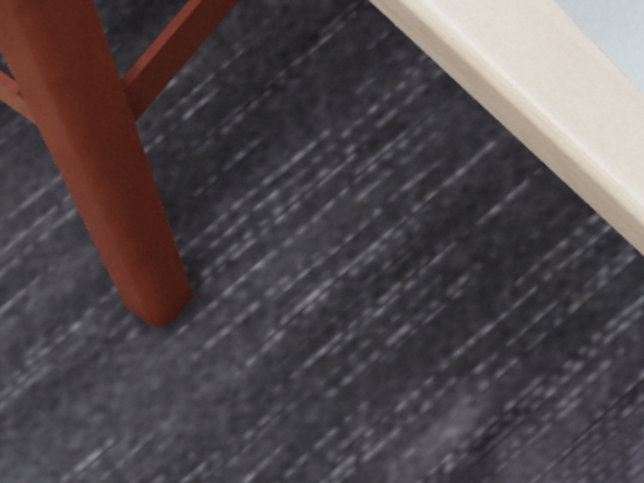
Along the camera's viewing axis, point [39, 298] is 2.04 meters out.
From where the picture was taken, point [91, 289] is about 2.04 meters away.
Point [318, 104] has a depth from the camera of 2.07 meters.
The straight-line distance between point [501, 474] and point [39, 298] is 0.34 meters.
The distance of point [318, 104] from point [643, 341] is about 0.29 meters.
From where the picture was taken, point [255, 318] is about 2.01 meters away.
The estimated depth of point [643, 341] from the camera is 1.96 meters.
